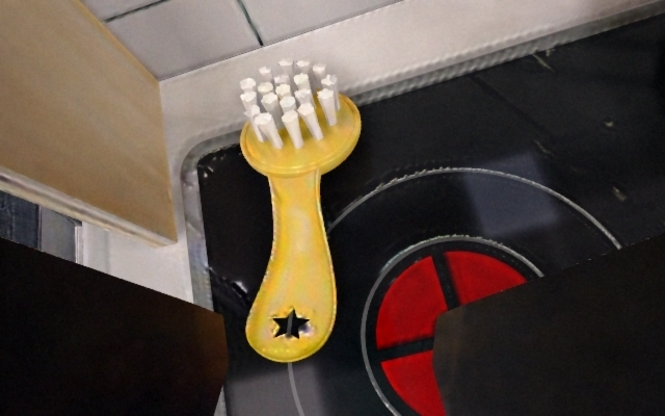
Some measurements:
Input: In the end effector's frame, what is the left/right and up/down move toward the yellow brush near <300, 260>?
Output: 0.4 in to the left, 0.7 in down
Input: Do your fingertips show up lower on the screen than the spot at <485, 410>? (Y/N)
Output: N
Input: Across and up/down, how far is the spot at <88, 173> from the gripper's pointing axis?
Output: 2.7 in to the left, 0.5 in up
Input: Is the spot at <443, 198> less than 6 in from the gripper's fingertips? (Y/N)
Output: Y
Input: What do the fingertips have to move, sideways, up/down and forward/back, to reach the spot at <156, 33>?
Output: 2.6 in to the left, 1.9 in up, 4.5 in forward
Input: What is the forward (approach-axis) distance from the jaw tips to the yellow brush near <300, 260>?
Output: 2.3 in
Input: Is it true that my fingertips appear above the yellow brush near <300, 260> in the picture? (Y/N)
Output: N
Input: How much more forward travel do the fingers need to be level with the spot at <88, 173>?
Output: 2.1 in
